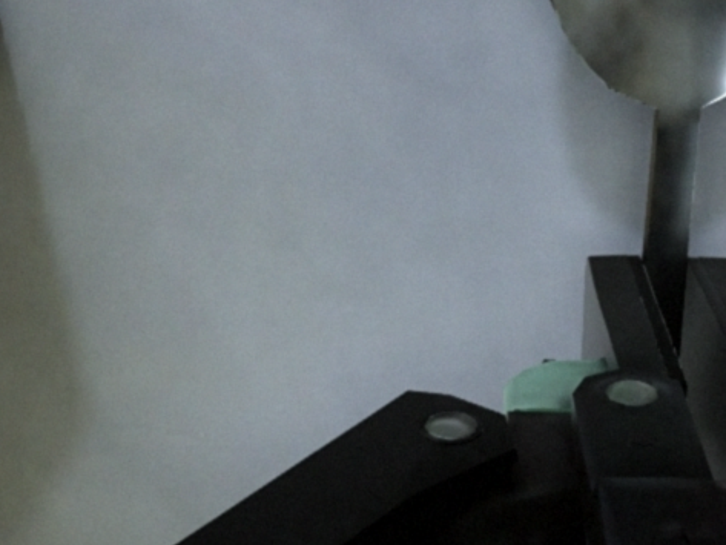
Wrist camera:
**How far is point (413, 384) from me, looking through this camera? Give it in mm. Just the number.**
211

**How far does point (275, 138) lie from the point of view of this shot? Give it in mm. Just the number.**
196

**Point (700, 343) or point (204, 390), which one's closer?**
point (700, 343)

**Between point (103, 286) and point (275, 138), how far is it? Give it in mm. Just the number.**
39

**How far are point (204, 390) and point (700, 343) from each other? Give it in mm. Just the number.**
91

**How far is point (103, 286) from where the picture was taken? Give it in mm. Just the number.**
210

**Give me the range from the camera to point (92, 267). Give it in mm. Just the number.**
208

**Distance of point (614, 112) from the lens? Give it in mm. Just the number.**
188

